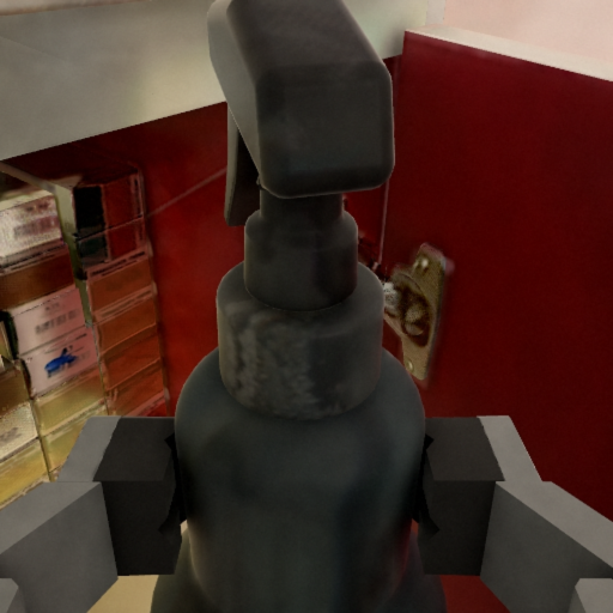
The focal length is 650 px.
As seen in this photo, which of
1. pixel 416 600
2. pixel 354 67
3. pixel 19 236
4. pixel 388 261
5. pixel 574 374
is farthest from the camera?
pixel 19 236

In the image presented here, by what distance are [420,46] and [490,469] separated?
17.1cm

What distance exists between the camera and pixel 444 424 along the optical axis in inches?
3.86

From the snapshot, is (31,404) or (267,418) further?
(31,404)

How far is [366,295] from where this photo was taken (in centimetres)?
8.5

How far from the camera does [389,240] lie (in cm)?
26.2

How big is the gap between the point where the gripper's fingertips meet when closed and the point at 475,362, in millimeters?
148

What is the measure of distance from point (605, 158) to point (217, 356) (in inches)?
5.17

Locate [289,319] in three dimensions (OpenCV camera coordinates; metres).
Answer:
(-0.002, 0.002, 0.080)

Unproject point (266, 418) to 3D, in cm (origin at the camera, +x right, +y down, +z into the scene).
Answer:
(-0.5, 1.5, 8.5)

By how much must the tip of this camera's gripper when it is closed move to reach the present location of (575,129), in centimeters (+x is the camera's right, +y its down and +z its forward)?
(7.6, -7.2, 7.2)

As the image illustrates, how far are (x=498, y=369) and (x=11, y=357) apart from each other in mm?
264

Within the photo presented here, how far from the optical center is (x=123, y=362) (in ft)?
1.40

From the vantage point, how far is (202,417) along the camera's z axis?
8.9cm

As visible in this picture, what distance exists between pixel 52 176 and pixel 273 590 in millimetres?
325

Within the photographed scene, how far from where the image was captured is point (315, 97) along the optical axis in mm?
63

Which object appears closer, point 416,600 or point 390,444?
point 390,444

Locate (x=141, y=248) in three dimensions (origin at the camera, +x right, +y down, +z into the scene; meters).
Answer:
(-0.103, -0.036, 0.403)

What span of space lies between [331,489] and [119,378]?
369mm

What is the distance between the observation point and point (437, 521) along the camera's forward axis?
0.09 meters

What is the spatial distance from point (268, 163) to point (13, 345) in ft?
1.08

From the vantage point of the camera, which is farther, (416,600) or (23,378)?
(23,378)

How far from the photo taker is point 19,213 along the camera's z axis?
12.96 inches

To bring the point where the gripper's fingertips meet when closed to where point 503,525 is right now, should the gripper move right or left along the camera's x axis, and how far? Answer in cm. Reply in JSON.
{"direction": "right", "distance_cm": 2.7}

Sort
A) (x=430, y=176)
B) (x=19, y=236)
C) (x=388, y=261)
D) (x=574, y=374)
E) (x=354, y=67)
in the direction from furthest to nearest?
(x=19, y=236), (x=388, y=261), (x=430, y=176), (x=574, y=374), (x=354, y=67)

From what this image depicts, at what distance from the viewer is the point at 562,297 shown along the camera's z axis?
0.20 m

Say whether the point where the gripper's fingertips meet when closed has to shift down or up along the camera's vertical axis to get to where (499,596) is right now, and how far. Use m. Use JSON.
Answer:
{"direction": "down", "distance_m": 0.018}
